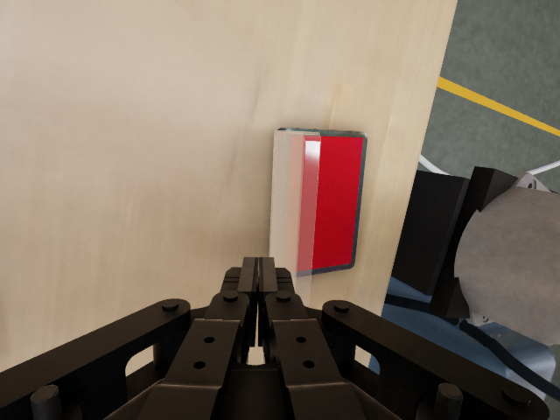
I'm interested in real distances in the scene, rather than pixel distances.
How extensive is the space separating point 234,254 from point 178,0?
180 mm

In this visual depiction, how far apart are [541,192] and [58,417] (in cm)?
43.2

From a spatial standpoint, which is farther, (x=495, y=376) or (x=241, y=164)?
(x=241, y=164)

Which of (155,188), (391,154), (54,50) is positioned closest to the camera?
(54,50)

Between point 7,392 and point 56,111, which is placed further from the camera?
point 56,111

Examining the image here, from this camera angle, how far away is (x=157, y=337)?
9.5 cm

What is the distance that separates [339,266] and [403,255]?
6.21 inches

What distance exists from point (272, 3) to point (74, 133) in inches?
6.28

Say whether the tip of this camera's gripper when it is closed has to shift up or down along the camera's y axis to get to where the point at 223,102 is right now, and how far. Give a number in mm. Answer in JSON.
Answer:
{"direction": "up", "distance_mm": 109}

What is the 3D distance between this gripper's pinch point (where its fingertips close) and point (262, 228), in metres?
0.13

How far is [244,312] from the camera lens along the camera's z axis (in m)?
0.10

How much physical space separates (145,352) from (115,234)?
96 mm

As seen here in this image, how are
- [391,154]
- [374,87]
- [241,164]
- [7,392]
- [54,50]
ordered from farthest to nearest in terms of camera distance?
[391,154]
[374,87]
[241,164]
[54,50]
[7,392]

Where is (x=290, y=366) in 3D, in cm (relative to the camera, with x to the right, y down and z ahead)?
(0.2, 3.4, 7.4)

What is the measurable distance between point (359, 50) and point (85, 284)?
27.2 centimetres

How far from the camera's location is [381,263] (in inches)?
13.75

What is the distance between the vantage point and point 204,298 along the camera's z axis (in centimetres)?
27.2

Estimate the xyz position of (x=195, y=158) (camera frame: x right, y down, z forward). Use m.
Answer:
(-0.060, -0.036, 0.244)

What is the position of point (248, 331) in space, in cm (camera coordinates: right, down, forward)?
(-1.0, 4.0, 11.4)

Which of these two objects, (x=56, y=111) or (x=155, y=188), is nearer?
(x=56, y=111)

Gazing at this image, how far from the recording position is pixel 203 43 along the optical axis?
229 millimetres

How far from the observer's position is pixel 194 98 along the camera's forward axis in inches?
9.24

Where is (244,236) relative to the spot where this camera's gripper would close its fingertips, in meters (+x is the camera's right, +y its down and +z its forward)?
(-0.019, -0.011, 0.123)

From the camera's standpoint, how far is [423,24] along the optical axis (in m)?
0.30

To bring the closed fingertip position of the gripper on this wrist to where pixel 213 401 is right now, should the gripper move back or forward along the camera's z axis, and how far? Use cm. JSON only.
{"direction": "back", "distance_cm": 9.1}

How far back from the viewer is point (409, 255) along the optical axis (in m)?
0.42

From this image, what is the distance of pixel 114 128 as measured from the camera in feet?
0.71
